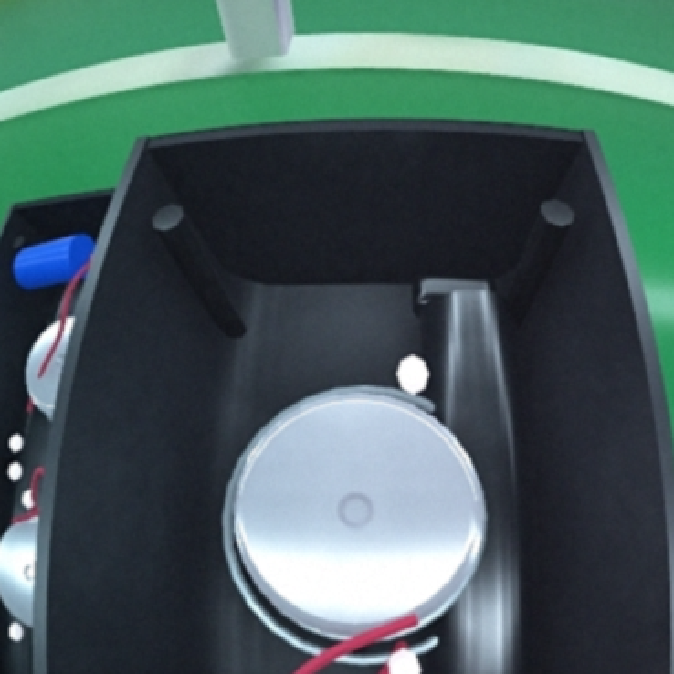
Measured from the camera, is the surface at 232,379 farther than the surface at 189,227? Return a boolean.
True
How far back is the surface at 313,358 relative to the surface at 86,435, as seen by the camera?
5.8 cm.
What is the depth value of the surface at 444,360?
11.0 cm.
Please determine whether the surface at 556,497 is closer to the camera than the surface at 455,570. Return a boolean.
False
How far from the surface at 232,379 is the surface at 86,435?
5.6 cm.
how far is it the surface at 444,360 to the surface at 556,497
3.9 cm.
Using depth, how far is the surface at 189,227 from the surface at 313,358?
5.2 cm.
